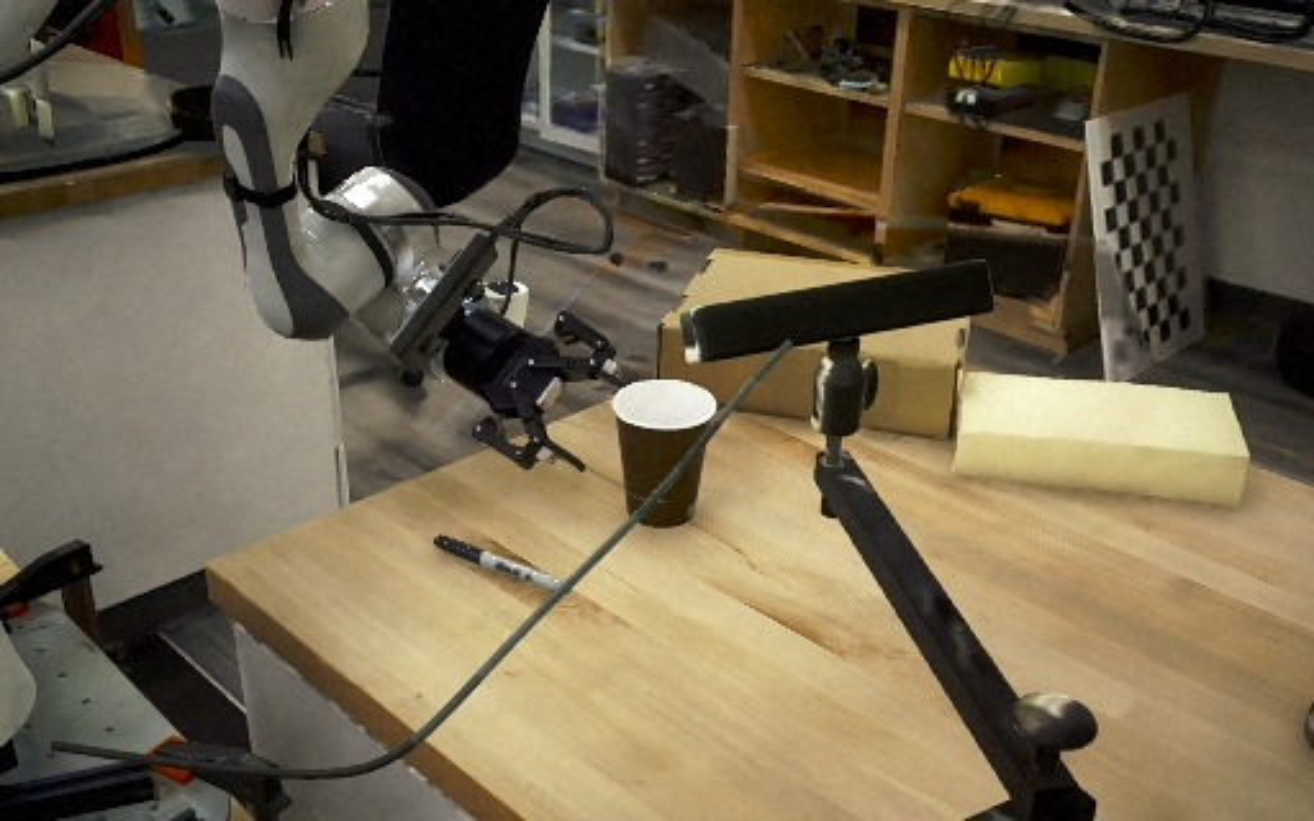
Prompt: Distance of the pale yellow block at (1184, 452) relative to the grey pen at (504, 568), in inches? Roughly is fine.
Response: around 24 inches

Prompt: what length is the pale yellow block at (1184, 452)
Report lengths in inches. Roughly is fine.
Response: around 10 inches

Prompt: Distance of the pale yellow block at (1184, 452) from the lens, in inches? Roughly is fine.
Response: around 47 inches

